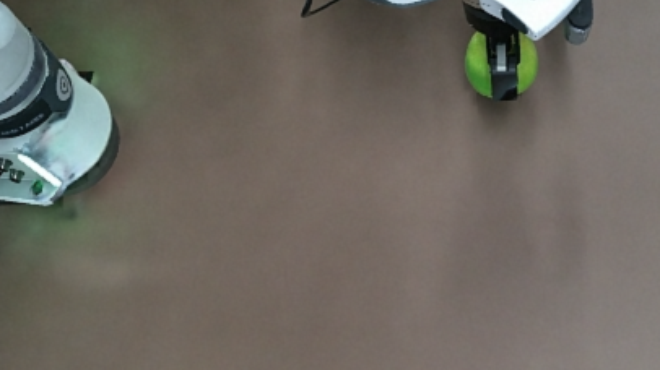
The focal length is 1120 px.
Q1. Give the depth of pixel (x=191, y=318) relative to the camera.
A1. 1.26 metres

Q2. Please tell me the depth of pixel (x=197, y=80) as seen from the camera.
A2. 1.38 metres

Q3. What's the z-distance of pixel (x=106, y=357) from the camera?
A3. 1.27 metres

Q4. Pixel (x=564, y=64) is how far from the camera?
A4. 1.29 metres

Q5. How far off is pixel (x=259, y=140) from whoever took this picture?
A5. 1.33 metres

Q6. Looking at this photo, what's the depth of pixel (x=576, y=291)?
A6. 1.18 metres

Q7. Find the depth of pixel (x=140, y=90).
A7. 1.39 metres

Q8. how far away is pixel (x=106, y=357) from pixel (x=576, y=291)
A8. 0.53 metres

